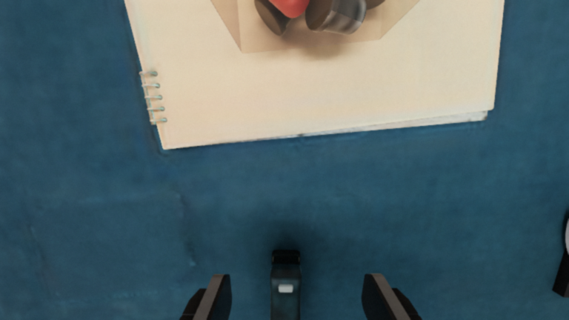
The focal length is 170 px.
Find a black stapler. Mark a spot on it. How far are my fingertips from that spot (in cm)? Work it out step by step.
Where the fingertips would meet: pixel (297, 287), depth ~ 8.6 cm
Black stapler: pixel (289, 307), depth ~ 14.5 cm
Ahead = object depth - fingertip depth = 14.5 - 8.6 = 5.9 cm
Right of the fingertips ~ -0.2 cm
Down from the fingertips ~ 6.0 cm
Total distance = sqrt(ahead**2 + right**2 + down**2) = sqrt(5.9**2 + (-0.2)**2 + 6.0**2) = 8.4 cm
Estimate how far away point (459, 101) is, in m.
0.15
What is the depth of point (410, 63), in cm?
14.3
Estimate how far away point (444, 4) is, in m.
0.14
